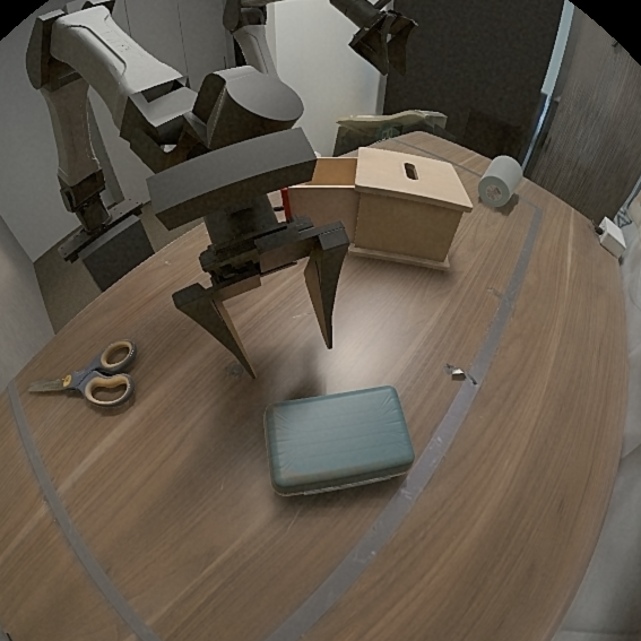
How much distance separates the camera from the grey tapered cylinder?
0.459 m
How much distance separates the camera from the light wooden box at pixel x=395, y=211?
0.344 m
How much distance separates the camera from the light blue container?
0.224 m
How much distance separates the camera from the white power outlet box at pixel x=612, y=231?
0.469 m
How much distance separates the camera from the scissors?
0.292 m
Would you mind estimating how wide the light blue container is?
0.078 m
